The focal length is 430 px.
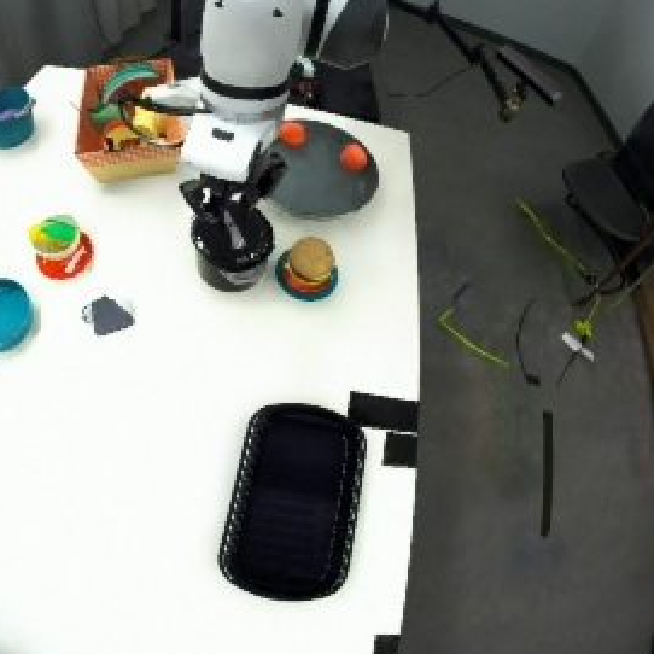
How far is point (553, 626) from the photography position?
1180 millimetres

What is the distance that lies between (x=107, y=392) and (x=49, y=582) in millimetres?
276

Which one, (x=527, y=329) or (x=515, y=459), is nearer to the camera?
(x=515, y=459)

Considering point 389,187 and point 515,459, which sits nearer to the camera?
point 389,187

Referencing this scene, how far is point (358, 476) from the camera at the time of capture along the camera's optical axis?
0.525 m

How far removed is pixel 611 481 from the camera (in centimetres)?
147.5

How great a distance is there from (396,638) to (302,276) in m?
0.531

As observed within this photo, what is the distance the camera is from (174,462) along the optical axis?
1.667ft

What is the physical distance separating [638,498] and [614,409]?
17.07 inches

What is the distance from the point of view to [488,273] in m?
1.784

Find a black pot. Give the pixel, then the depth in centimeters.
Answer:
(211, 273), 57.4 centimeters

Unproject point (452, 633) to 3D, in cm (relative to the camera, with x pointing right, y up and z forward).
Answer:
(41.2, -101.9, 113.1)

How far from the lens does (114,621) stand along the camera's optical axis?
15.82 inches

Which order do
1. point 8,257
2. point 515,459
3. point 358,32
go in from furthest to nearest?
1. point 515,459
2. point 8,257
3. point 358,32

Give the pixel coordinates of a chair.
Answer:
(611, 201)

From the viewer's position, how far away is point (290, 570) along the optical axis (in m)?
0.484

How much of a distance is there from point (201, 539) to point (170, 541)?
0.126ft

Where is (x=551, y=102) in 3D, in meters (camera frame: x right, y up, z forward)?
(0.448, 0.403, 0.669)

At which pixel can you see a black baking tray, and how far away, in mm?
(269, 544), 492 mm

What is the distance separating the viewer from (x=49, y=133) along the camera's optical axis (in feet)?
2.155
